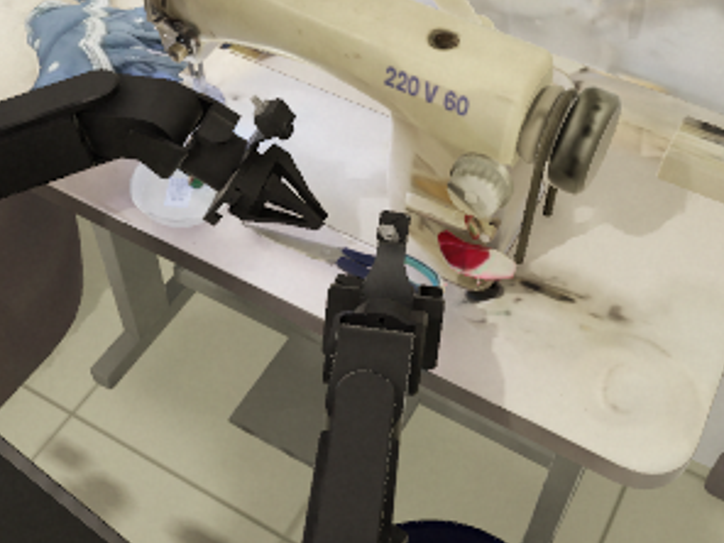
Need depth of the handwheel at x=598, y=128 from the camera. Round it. It's roughly 80 cm from the lens.
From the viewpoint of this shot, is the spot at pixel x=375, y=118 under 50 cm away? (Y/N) N
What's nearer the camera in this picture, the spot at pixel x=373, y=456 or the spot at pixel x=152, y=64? It's the spot at pixel x=373, y=456.
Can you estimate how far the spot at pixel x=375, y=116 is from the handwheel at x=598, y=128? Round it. Somewhere around 35 cm.
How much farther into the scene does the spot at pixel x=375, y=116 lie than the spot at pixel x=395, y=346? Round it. By about 37 cm.
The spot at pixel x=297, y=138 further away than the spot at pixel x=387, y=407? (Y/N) Y
